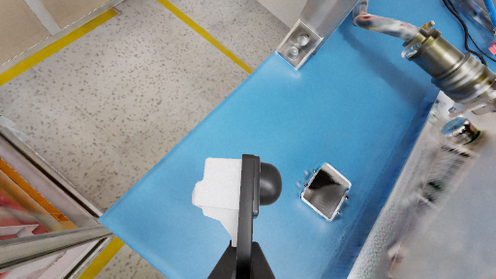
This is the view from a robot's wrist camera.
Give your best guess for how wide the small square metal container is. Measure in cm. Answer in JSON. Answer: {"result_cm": 4.4}
